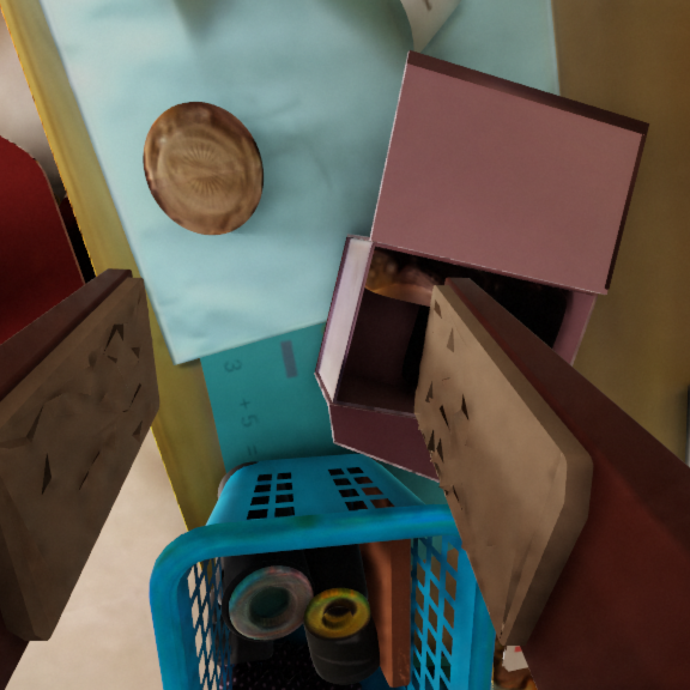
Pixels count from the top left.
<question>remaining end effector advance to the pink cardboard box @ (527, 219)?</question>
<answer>20.1 cm</answer>
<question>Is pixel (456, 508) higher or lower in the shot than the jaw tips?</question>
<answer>Lower</answer>
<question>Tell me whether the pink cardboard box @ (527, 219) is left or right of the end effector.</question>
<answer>Right</answer>
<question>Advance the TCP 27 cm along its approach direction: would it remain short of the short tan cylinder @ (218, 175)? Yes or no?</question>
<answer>No</answer>
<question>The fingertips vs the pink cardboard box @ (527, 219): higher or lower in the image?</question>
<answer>Lower</answer>
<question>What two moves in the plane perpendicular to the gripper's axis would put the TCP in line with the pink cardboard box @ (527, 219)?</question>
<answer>Right: 12.8 cm, then down: 2.3 cm</answer>
